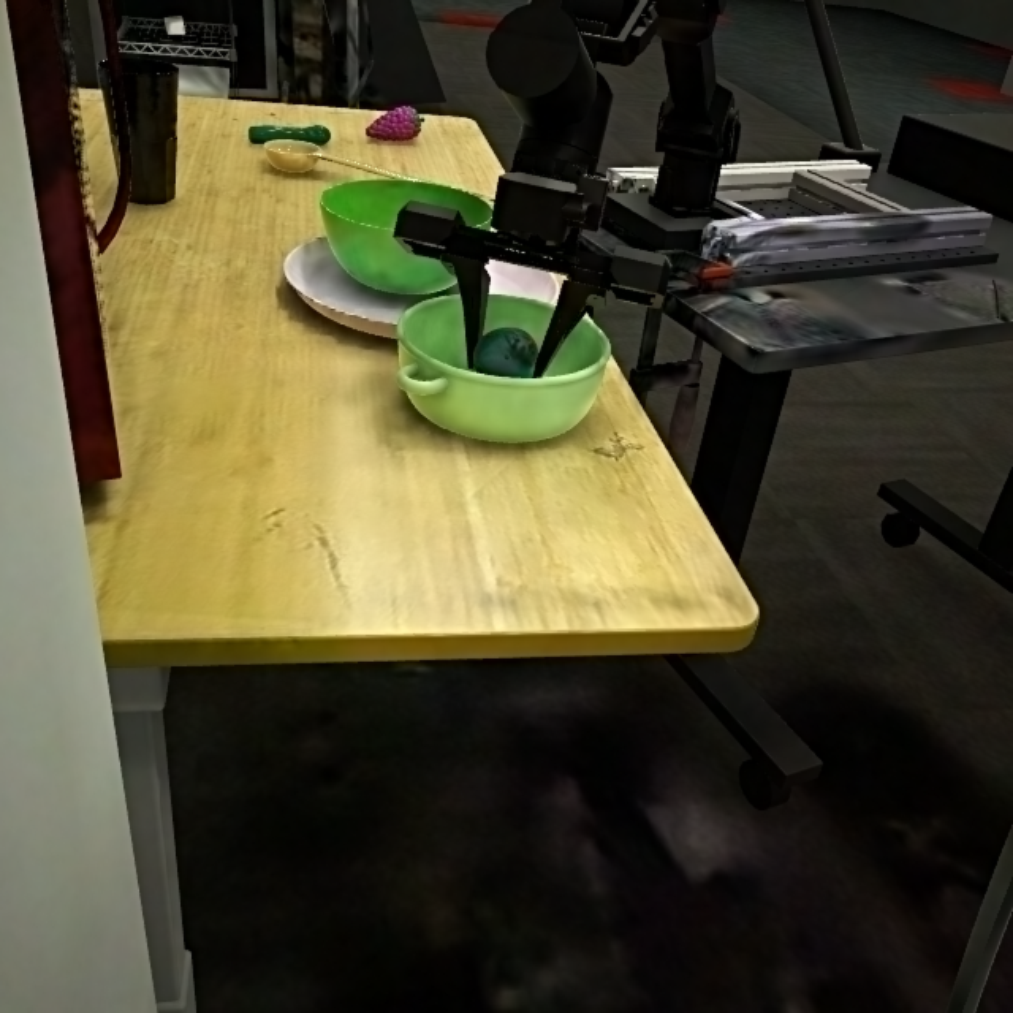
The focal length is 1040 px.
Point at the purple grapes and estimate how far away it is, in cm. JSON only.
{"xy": [407, 124], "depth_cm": 139.4}
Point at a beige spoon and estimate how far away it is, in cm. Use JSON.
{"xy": [287, 157], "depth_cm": 120.9}
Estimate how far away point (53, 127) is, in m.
0.481
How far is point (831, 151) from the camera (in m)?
1.639
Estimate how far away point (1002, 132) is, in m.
1.570
